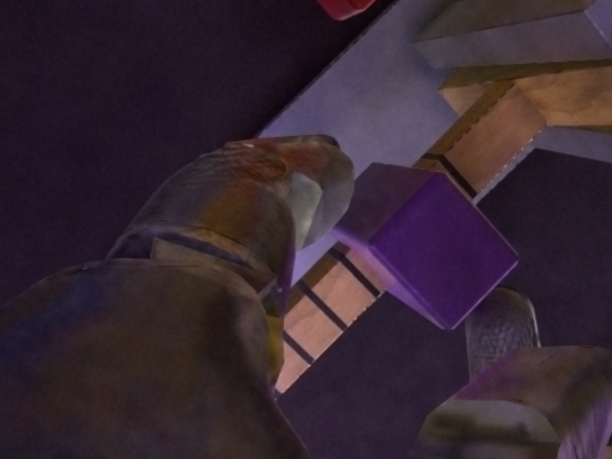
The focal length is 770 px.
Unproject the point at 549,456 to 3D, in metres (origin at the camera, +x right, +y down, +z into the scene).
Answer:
(0.022, 0.021, 0.068)

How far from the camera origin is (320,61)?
225 millimetres

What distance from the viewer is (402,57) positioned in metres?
0.219

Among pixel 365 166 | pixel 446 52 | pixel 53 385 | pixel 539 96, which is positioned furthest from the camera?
pixel 365 166

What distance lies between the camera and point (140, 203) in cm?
22.6

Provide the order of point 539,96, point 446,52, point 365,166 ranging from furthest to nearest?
1. point 365,166
2. point 446,52
3. point 539,96

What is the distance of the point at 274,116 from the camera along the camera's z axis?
8.92 inches

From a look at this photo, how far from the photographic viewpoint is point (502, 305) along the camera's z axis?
0.501 ft

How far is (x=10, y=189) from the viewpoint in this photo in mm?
221

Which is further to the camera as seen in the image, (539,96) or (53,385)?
(539,96)

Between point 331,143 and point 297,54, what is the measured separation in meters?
0.092

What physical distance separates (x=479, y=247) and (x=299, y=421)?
0.127 meters

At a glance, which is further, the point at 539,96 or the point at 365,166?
the point at 365,166

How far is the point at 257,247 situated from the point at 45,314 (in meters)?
0.033

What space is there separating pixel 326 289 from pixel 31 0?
0.395 feet

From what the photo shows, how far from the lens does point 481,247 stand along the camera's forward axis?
13.8 cm

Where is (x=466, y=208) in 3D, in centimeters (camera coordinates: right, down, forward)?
(2.9, -0.4, 13.7)

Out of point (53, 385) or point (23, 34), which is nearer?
point (53, 385)

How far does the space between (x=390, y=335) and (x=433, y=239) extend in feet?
0.370

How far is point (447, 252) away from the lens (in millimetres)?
137

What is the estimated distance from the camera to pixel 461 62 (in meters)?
0.192

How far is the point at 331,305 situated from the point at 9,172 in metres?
0.111

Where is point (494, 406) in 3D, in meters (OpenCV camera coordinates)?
(0.018, 0.017, 0.073)
